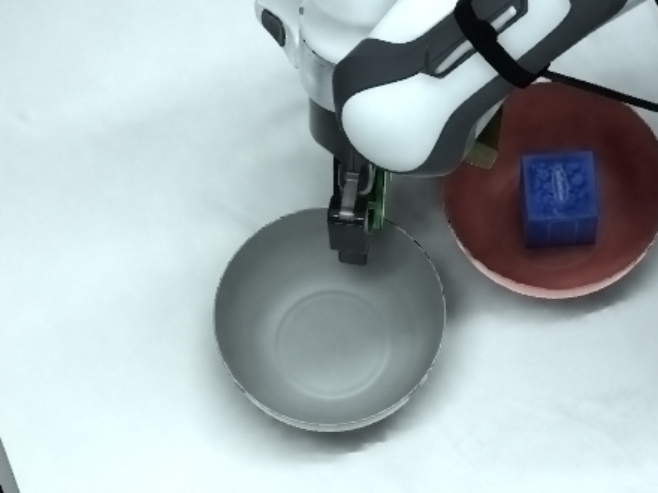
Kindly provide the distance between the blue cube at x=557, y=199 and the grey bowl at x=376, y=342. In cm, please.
17

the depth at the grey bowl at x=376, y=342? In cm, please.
192

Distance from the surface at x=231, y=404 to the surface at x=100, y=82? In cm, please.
29

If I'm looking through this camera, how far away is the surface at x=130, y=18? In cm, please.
204

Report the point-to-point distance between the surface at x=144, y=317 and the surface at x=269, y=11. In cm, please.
29

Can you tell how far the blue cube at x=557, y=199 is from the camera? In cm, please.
190

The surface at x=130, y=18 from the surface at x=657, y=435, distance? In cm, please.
54

